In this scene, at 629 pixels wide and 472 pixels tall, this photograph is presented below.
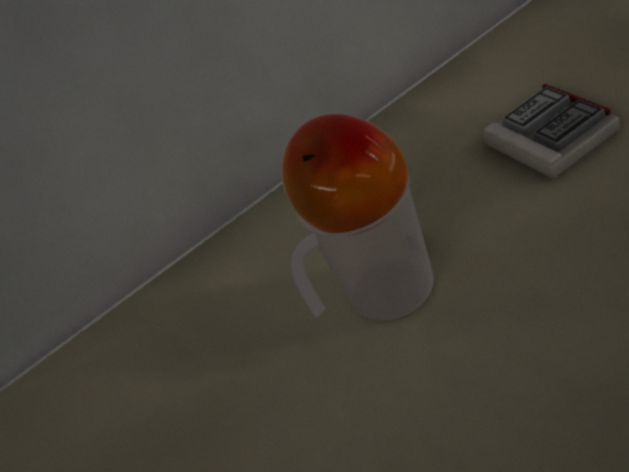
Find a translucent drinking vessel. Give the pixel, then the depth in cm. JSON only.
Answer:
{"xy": [385, 252], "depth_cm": 44.3}

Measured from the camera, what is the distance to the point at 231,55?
595 millimetres

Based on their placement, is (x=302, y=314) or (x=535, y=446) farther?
(x=302, y=314)

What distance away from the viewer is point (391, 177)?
41.6 centimetres

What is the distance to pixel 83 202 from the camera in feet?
1.902

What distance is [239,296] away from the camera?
22.34 inches

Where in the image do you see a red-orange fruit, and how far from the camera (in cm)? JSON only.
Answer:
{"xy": [349, 167], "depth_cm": 40.8}

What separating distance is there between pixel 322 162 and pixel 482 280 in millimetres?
157

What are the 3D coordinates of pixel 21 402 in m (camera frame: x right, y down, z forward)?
(-0.241, 0.137, 0.571)

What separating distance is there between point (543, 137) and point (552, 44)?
16.6 centimetres

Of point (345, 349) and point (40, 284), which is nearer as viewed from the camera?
point (345, 349)

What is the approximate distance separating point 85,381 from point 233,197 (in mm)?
212

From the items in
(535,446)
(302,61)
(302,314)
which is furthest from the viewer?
(302,61)

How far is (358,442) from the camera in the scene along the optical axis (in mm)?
433

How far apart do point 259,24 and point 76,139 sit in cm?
18.3

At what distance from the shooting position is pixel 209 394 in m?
0.504

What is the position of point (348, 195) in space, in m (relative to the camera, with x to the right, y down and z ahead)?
(0.020, -0.024, 0.409)

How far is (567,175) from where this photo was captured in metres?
0.532

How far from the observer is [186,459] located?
18.52 inches
